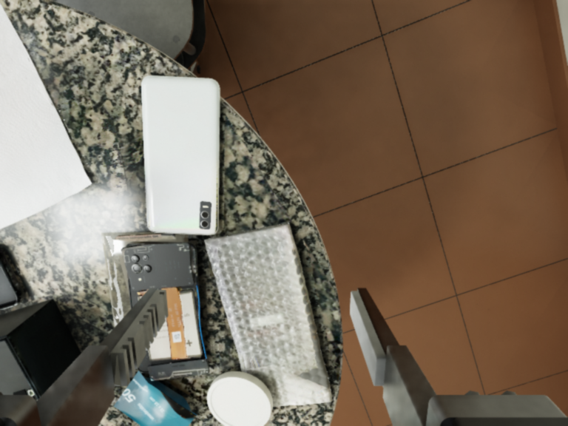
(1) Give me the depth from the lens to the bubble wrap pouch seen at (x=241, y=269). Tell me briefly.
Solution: Roughly 0.392 metres.
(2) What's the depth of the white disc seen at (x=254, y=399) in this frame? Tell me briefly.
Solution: Close to 0.419 metres.
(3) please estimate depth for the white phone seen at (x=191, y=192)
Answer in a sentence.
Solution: I'd say 0.374 metres.
